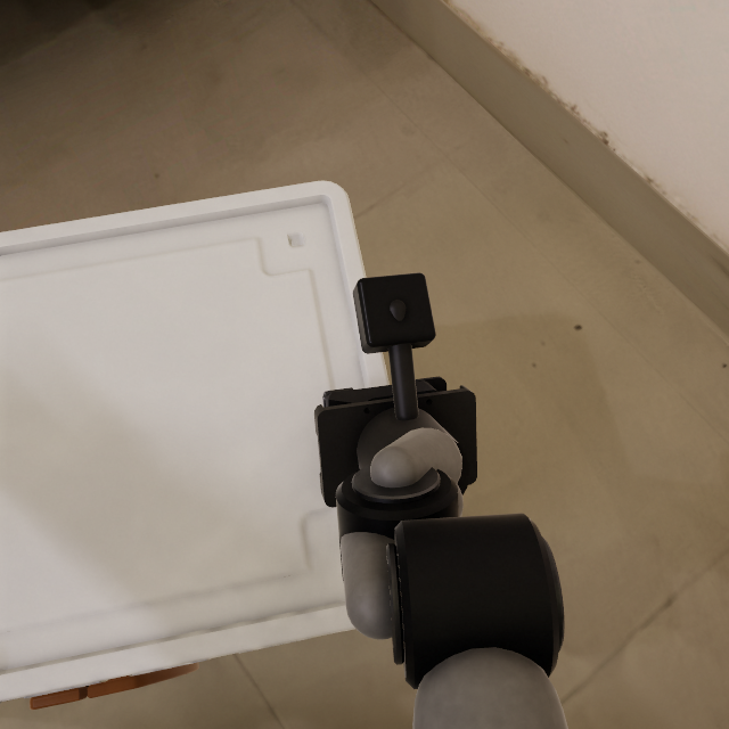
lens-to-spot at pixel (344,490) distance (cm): 31.4
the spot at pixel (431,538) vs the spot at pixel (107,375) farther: spot at pixel (107,375)
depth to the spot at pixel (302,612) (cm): 46.0
